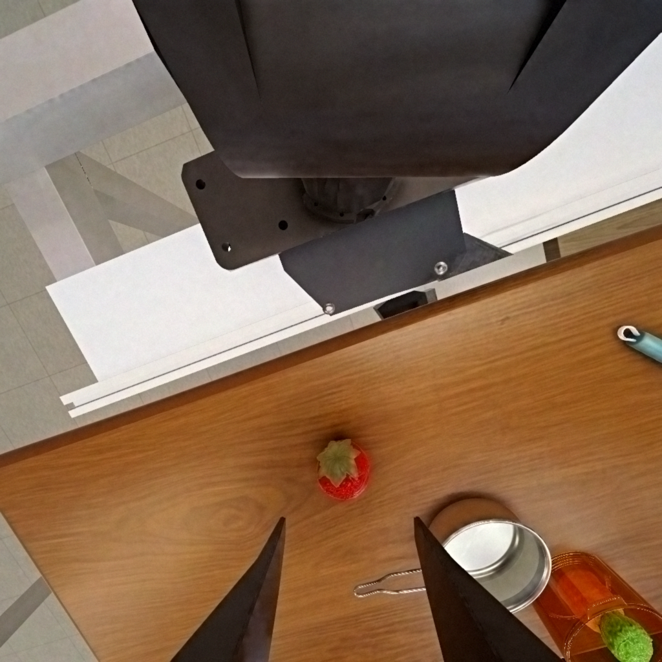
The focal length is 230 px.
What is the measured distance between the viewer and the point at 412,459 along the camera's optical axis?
0.204 meters

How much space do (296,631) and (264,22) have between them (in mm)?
399

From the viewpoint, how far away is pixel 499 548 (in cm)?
21.7

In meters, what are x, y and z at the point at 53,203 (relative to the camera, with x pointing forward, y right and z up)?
(0.199, -0.236, 0.108)

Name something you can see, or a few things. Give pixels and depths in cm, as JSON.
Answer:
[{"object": "red toy strawberry", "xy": [339, 456], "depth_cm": 17.4}]

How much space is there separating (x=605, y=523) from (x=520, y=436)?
0.412ft

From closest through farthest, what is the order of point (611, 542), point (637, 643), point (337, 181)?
point (337, 181), point (637, 643), point (611, 542)

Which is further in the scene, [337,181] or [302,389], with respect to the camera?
[302,389]

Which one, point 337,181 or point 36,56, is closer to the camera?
point 337,181

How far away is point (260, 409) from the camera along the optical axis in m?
0.196

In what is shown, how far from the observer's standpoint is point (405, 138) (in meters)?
0.044

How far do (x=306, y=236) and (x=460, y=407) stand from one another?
18.2 centimetres

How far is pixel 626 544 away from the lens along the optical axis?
21.8 centimetres

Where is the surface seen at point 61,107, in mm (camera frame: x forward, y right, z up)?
(159, -183, 152)

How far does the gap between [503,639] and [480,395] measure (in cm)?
14.6

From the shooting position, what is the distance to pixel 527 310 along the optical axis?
183mm

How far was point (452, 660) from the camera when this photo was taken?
0.091 metres

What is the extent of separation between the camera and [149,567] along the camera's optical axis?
22.2 centimetres
